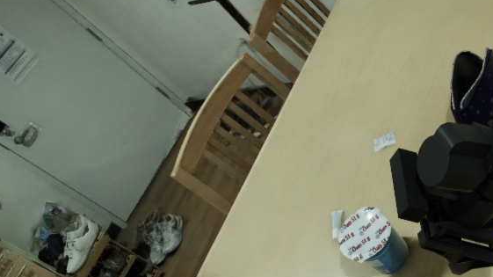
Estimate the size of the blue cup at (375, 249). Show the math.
Actual span ≈ 11.5 cm
Opposite edges: (350, 216), (393, 273)
Span in pixels = √((393 - 350)² + (273 - 216)²) = 71 px
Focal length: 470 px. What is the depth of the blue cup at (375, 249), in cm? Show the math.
Depth = focal length · actual span / span in pixels = 470 · 11.5 / 71 = 76.1 cm
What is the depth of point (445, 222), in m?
0.569
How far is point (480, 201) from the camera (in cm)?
54.3
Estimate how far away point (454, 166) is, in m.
0.493
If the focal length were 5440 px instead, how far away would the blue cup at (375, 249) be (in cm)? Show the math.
Depth = focal length · actual span / span in pixels = 5440 · 11.5 / 71 = 881.1 cm
